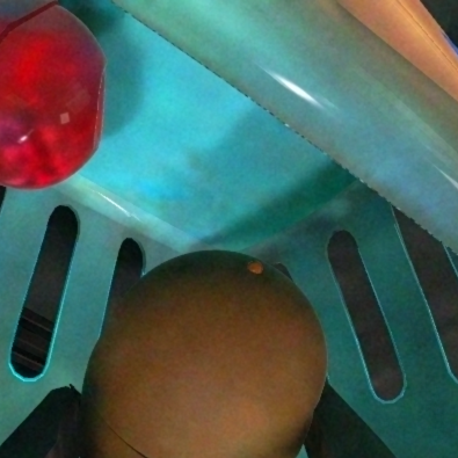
- gripper approach distance the red fruit: 5.8 cm
- the red fruit lateral position vs fingertips: 4.5 cm left
